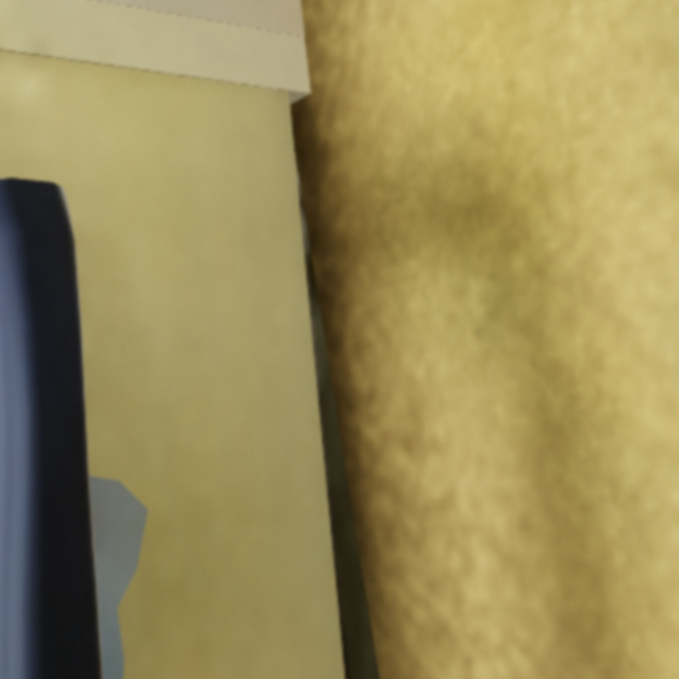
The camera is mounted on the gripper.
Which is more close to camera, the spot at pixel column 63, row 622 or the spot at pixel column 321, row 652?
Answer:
the spot at pixel column 63, row 622
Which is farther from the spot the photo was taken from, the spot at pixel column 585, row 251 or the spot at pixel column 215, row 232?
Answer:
the spot at pixel column 215, row 232
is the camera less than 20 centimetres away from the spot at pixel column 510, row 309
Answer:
no
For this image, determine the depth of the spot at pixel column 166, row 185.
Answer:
around 39.9 centimetres
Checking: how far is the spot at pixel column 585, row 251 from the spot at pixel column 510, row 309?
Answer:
around 3.3 centimetres
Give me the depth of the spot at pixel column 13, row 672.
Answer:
around 26.0 centimetres
